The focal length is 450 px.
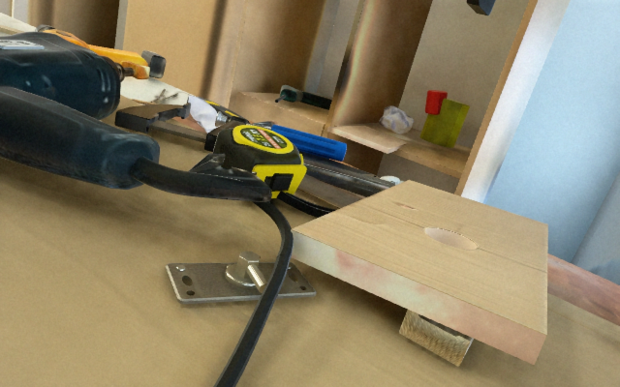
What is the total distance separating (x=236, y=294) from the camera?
238mm

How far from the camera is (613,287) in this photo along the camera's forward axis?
1.598ft

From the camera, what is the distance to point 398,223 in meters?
0.333

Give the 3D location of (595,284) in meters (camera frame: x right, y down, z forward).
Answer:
(0.301, 0.097, 0.479)

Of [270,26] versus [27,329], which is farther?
[270,26]

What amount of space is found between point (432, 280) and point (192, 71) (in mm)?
1540

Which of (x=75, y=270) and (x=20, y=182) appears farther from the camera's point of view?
(x=20, y=182)

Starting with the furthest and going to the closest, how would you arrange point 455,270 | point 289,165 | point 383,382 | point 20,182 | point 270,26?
point 270,26
point 289,165
point 20,182
point 455,270
point 383,382

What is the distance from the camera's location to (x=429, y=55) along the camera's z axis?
5.417 feet

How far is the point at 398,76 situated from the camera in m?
1.627

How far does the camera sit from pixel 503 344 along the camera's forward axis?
22.3cm

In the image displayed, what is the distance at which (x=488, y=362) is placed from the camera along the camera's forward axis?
0.820 ft

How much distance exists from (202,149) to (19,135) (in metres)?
0.212

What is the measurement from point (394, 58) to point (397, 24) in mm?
119

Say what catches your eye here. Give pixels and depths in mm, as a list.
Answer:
- black drill cord [258,323]: 198 mm
- bar clamp [124,119]: 450 mm
- metal plate [217,285]: 240 mm
- wooden board [501,306]: 232 mm
- dark blue corded drill [47,128]: 265 mm

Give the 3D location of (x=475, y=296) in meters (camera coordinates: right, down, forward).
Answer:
(0.086, 0.054, 0.237)

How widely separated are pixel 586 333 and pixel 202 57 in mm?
1504

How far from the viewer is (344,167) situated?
0.567m
